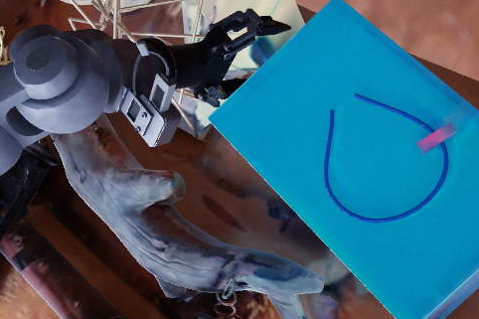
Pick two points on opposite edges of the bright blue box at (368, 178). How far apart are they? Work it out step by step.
Physical size ≈ 21.5 cm
Edge pixels: (313, 231), (458, 94)
Apparent size = √((458 − 313)² + (231 − 94)²) = 199 px
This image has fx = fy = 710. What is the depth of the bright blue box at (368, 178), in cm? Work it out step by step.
Distance = focal length × physical size / apparent size = 710 × 21.5 / 199 = 76.7 cm
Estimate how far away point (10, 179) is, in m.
1.047
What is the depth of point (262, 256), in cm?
90.5
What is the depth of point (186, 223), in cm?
95.4
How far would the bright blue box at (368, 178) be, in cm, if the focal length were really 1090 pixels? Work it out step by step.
Distance = focal length × physical size / apparent size = 1090 × 21.5 / 199 = 117.8 cm
